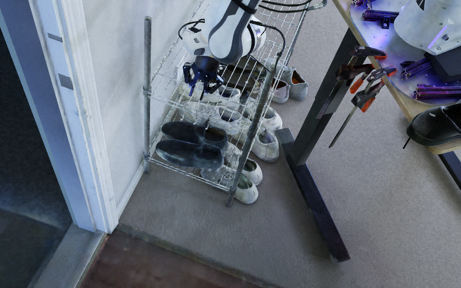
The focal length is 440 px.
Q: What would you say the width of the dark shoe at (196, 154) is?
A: 0.10 metres
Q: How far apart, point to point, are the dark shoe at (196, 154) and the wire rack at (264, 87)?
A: 0.61 metres
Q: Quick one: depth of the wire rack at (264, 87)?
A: 1.27 metres
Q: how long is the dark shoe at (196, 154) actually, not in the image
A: 0.29 metres
